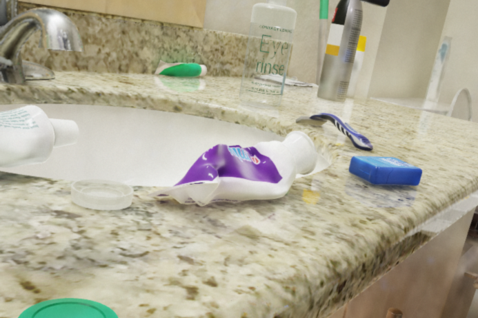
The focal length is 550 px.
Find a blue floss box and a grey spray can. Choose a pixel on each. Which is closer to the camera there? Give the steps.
Blue floss box: pixel (401, 173), depth ≈ 43.5 cm
Grey spray can: pixel (333, 72), depth ≈ 94.7 cm
Depths: 43.5 < 94.7
Closer to the camera: blue floss box
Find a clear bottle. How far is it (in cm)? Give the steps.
Pixel: (260, 65)
Edges: (258, 107), (275, 4)
Size in the image = √((275 − 258)² + (107 − 4)²) = 104 px
True size ≈ 12.7 cm
Depth = focal length × true size ÷ size in the image = 550 × 12.7 ÷ 104 = 67.2 cm
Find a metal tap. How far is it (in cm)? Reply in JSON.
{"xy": [38, 18], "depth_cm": 53.0}
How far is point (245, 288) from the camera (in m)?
0.23
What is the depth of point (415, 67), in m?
1.97
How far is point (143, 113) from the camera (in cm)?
70.4
